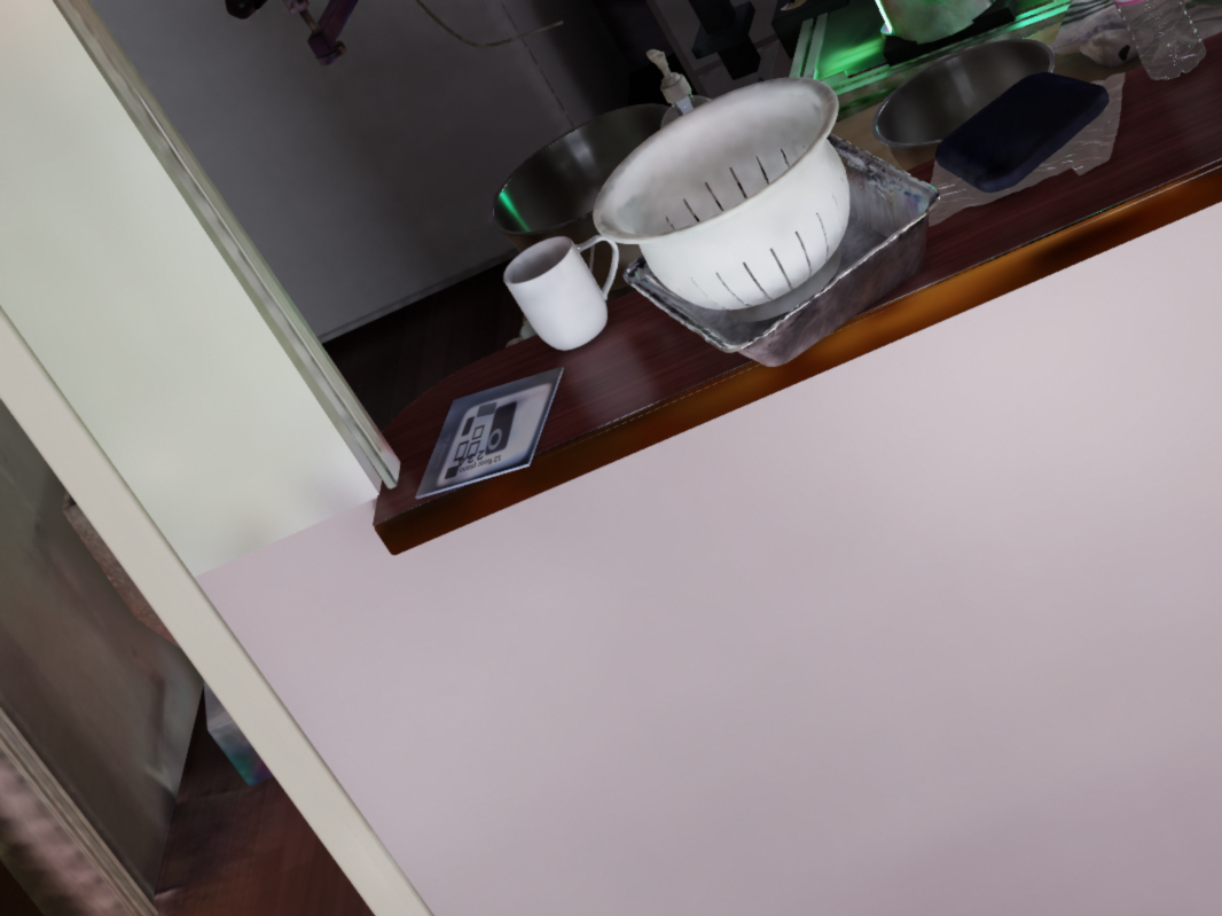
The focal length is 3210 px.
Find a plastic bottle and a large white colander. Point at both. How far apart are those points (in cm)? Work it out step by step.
Plastic bottle: pixel (1154, 30), depth ≈ 316.7 cm
Large white colander: pixel (725, 272), depth ≈ 310.5 cm
Difference in the image plane ≈ 48.9 cm
Depth difference = 316.7 - 310.5 = 6.2 cm
Distance = sqrt(difference in the image plane^2 + depth difference^2) = sqrt(48.9^2 + 6.2^2) = 49.3 cm
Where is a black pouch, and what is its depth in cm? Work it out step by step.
Position in the image: (1008, 138)
Edges: (959, 177), (1083, 81)
Size in the image = sqrt((1083 - 959)^2 + (177 - 81)^2) = 157 px
Physical size ≈ 16.5 cm
Distance from the camera = focal length * physical size / size in the image = 3210 * 16.5 / 157 = 337.4 cm
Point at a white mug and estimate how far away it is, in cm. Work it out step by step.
Position in the image: (566, 290)
Edges: (525, 315), (618, 257)
Size in the image = sqrt((618 - 525)^2 + (315 - 257)^2) = 110 px
Physical size ≈ 11.8 cm
Distance from the camera = focal length * physical size / size in the image = 3210 * 11.8 / 110 = 344.3 cm
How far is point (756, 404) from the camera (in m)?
3.24
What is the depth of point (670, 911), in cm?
359.1
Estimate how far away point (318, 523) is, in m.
3.32
